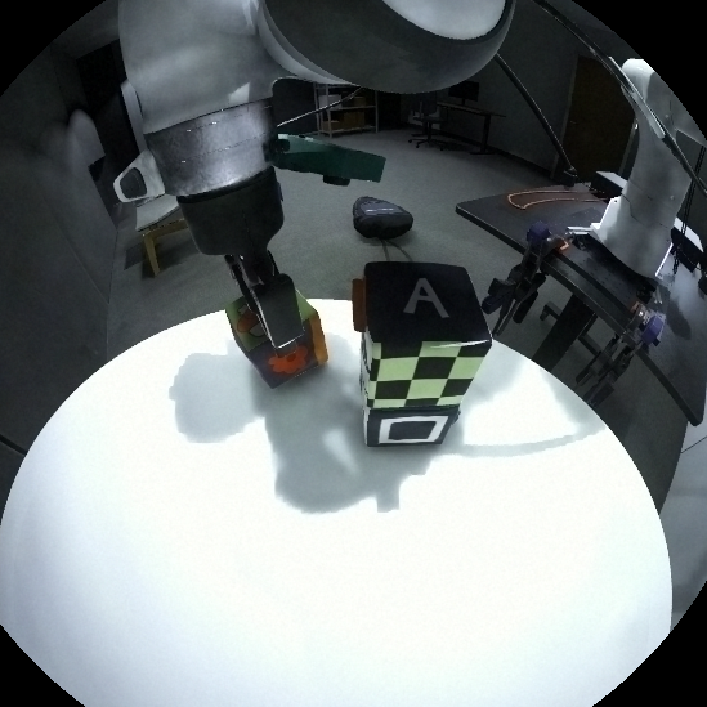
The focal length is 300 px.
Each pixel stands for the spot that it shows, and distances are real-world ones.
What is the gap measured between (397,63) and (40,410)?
47.40 inches

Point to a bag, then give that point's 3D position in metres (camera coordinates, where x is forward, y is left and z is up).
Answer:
(371, 218), at (1.696, -0.118, 0.834)

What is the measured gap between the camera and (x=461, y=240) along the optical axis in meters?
1.866

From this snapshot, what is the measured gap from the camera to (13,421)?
0.418 m

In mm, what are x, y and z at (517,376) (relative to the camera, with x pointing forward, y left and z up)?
(327, -203, -27)

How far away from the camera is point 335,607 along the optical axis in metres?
0.189

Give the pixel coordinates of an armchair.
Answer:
(151, 223)

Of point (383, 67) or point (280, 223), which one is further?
point (280, 223)

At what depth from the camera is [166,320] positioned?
145.6 cm

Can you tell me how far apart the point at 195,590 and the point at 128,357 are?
34.5cm

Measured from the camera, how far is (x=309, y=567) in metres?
0.212

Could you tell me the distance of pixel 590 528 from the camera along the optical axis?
0.677 feet

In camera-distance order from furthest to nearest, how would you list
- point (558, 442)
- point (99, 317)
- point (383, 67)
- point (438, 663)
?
point (99, 317) > point (558, 442) > point (438, 663) > point (383, 67)

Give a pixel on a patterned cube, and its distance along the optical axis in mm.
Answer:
(390, 430), 251 mm

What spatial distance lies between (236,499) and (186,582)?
10.8cm

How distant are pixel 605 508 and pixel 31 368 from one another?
146.5 cm

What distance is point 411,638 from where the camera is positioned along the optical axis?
16.8 centimetres

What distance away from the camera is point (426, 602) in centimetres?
18.9

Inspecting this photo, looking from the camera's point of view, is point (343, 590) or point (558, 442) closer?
point (343, 590)

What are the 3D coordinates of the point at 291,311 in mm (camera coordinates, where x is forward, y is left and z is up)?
(209, 44, 31)
